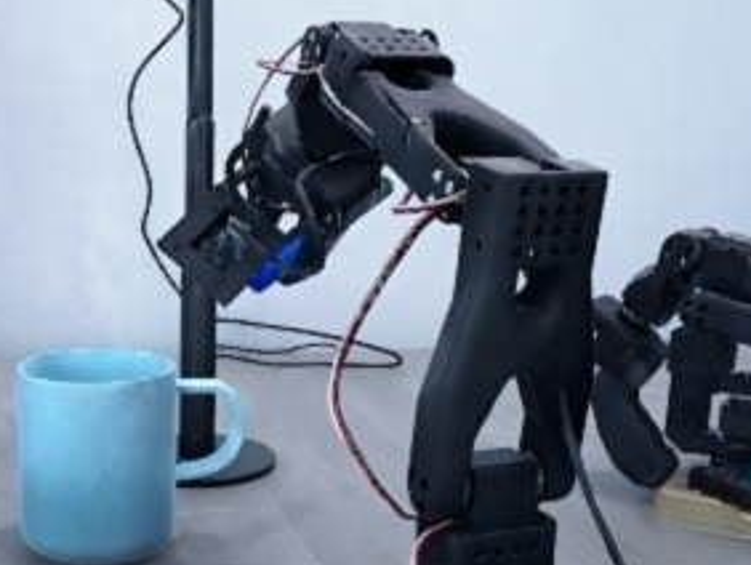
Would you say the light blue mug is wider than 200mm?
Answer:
no
